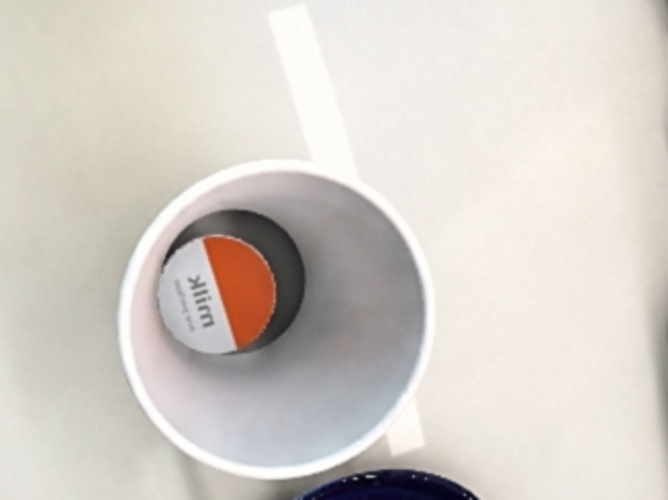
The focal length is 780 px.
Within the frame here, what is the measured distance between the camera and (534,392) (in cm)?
36.0

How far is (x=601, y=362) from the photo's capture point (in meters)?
0.369

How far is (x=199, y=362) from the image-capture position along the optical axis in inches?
11.44

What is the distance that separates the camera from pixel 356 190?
8.43 inches

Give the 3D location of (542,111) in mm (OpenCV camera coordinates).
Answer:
(98, -62, 352)

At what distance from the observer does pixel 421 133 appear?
0.337m

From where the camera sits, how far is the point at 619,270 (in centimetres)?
36.8

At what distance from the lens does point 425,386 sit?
13.61 inches

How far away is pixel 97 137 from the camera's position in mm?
302

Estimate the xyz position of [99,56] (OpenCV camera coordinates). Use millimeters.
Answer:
(-94, -79, 300)

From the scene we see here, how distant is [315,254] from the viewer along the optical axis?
11.85 inches

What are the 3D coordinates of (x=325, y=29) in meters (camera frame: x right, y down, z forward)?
(-0.002, -0.093, 0.324)
